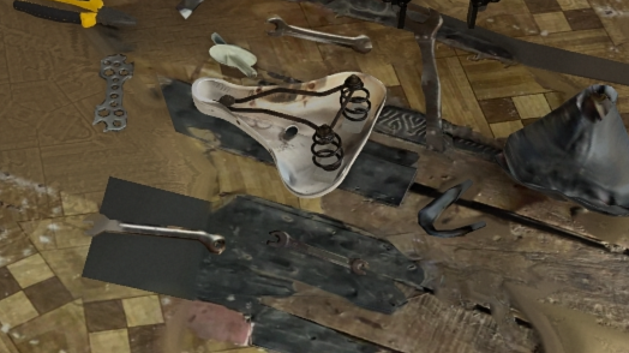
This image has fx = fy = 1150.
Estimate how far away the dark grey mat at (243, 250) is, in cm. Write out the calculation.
Real size ≈ 38.9 cm
Edges: (104, 232), (418, 273)
Apparent size = √((418 − 104)² + (273 − 232)²) = 317 px
Depth = focal length × real size ÷ apparent size = 1150 × 38.9 ÷ 317 = 141.1 cm
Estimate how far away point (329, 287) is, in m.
1.38
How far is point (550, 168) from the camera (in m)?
1.48
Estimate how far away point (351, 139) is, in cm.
150.6
